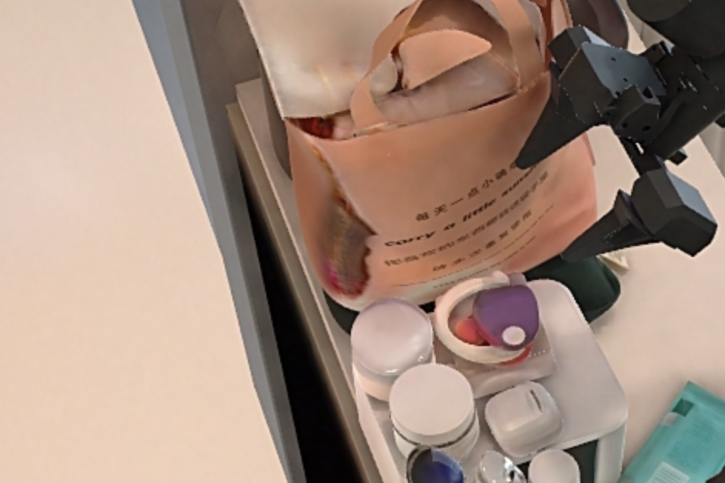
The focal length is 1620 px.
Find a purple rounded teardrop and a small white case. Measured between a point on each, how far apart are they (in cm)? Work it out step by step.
Purple rounded teardrop: at (511, 329), depth ~ 125.4 cm
Small white case: at (530, 428), depth ~ 124.1 cm
Difference across the image ~ 7.6 cm
Depth difference = 125.4 - 124.1 = 1.3 cm
Distance = sqrt(difference across the image**2 + depth difference**2) = sqrt(7.6**2 + 1.3**2) = 7.7 cm
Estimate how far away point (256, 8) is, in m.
1.21
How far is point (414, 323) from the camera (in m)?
1.27
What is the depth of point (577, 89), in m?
1.06
